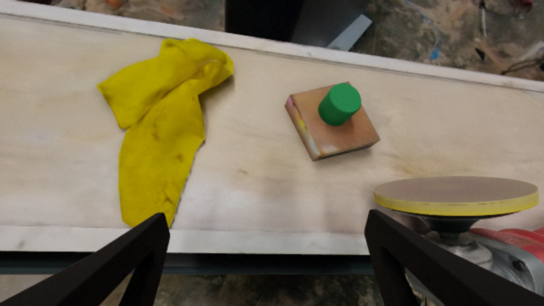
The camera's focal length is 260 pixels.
> In which direction and by how much should the end effector translate sideways to align with the yellow cloth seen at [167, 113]? [cm] Roughly is fine.
8 centimeters left
> Needed: the hand-frame displacement taking the fingertips to the green cylinder. [cm] Roughly is fine.
6 centimeters right, 1 centimeter up and 12 centimeters forward
> Say the move that gets the fingers lined up with point [398, 71]. [cm] Roughly is fine.
15 centimeters right and 2 centimeters up
